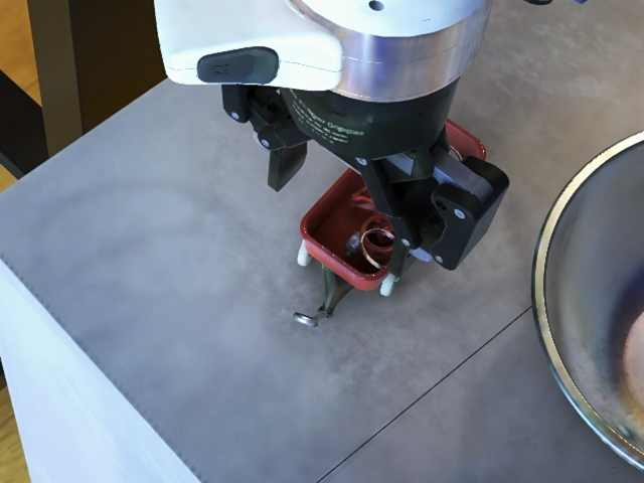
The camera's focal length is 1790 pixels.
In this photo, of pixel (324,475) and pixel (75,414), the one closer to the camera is pixel (324,475).
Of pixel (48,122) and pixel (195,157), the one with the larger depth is pixel (48,122).
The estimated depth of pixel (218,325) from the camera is 88.8 cm.
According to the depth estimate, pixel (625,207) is 88.9 cm from the camera.
